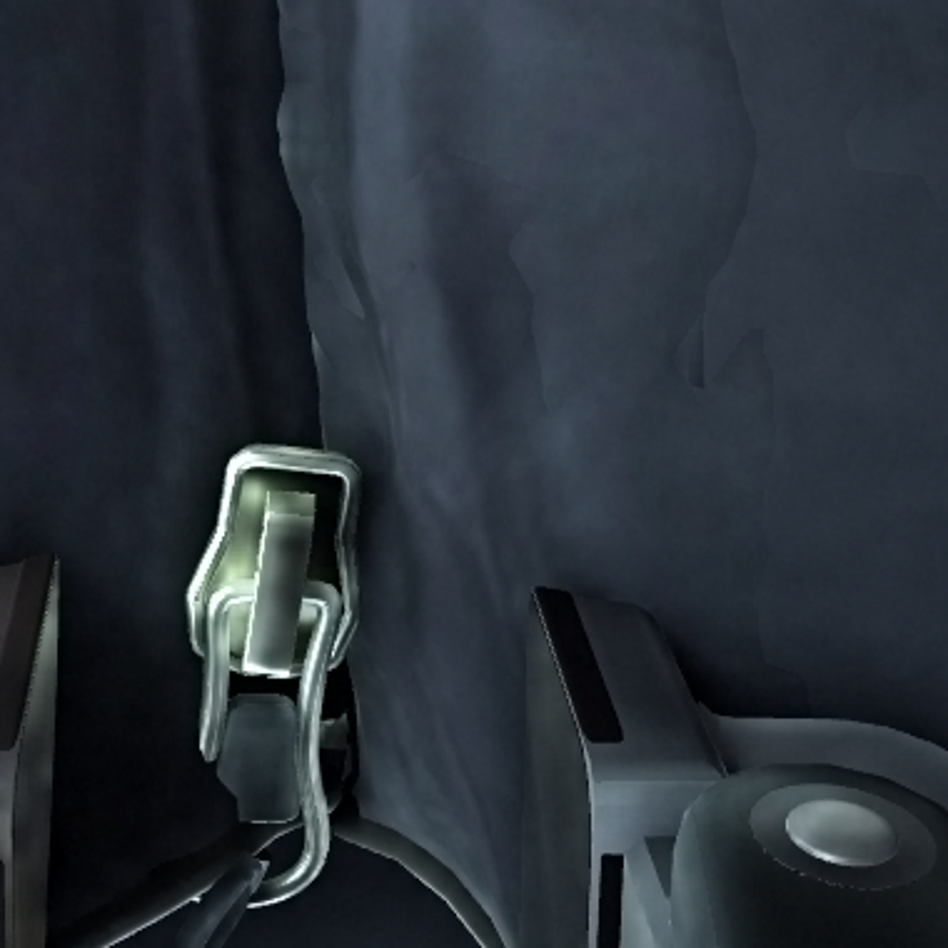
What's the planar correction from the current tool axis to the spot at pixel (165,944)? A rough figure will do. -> 1 cm left, 4 cm down
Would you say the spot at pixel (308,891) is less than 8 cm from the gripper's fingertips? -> yes
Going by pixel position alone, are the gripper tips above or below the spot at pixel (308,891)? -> above
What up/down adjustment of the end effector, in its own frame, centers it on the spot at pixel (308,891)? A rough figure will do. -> 3 cm down
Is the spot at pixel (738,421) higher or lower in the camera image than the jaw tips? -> higher
